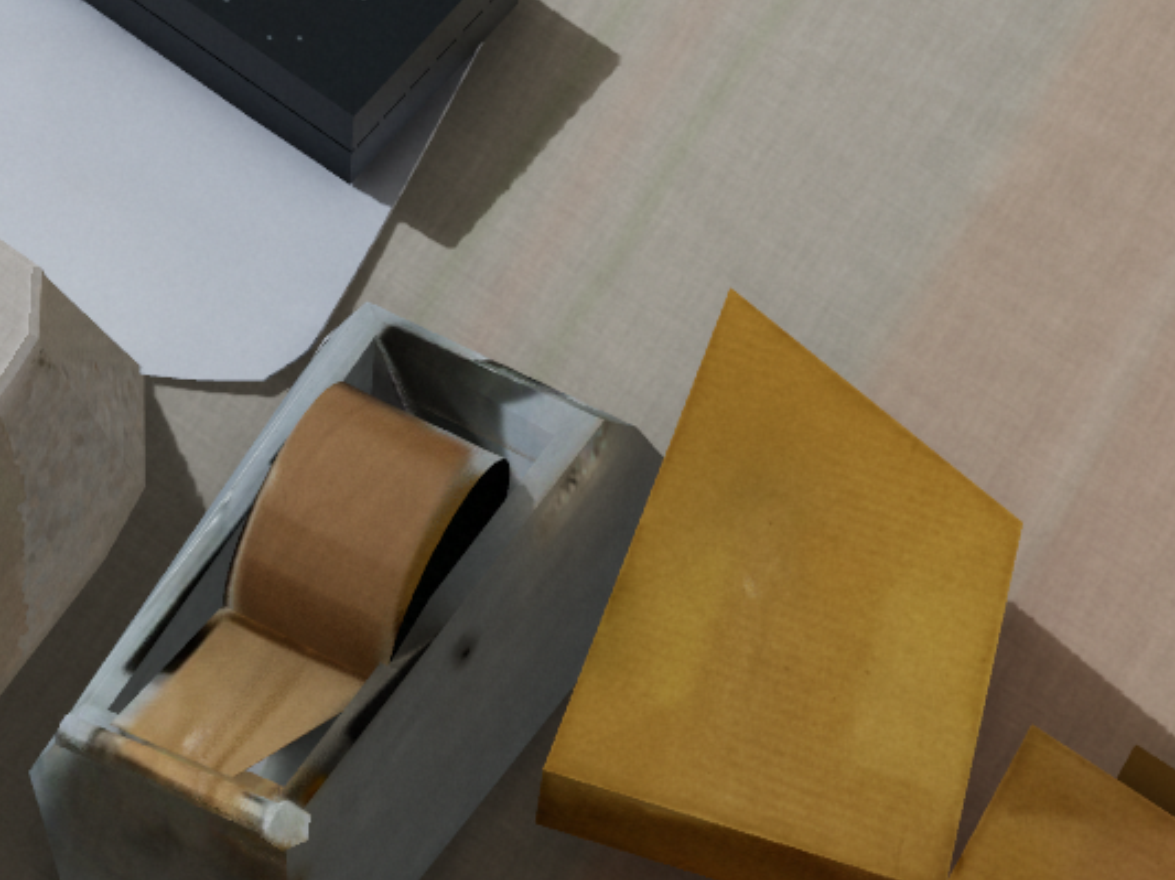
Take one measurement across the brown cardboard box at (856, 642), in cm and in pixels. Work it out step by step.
Actual span ≈ 11.4 cm
Endpoints: (628, 553), (987, 693)
Span in the image = √((987 − 628)² + (693 − 553)²) = 385 px
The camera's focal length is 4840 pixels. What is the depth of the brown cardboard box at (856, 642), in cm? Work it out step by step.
Distance from the camera = focal length × actual span / span in the image = 4840 × 11.4 / 385 = 143.3 cm
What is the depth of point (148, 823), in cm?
140.8
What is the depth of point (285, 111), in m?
1.57
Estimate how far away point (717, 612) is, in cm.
143.7
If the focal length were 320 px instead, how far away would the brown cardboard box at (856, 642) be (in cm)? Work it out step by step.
Distance from the camera = focal length × actual span / span in the image = 320 × 11.4 / 385 = 9.5 cm
